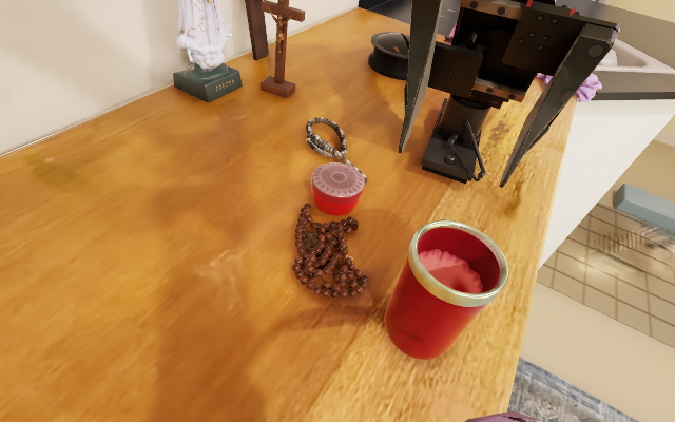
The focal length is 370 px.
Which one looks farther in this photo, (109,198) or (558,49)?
(109,198)

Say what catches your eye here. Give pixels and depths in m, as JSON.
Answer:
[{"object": "black round slotted container", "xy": [396, 71], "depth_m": 0.737}, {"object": "red candle jar", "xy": [469, 267], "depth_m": 0.315}, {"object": "brown bead rosary", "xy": [308, 253], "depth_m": 0.390}, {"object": "dark wooden crucifix", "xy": [254, 22], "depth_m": 0.675}]

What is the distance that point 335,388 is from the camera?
30.7 centimetres

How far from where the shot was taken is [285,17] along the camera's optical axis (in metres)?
0.561

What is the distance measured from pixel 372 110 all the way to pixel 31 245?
50.6 cm

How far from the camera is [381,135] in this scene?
1.937 ft

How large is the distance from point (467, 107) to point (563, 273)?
1.475 metres

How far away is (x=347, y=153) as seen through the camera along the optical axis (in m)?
0.544

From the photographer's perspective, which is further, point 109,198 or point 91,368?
point 109,198

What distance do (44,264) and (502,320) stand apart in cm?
45.4

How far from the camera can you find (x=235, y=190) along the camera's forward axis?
0.457 m

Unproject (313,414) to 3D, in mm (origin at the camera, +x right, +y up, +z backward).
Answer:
(-19, -161, -291)

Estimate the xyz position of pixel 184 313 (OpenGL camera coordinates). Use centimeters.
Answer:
(-14.0, -9.4, -33.5)

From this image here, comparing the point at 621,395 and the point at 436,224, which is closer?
the point at 436,224

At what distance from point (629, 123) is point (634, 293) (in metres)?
0.983

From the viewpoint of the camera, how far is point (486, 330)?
1.199 ft

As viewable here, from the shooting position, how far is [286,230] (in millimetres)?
422

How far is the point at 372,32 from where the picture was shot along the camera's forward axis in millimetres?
920
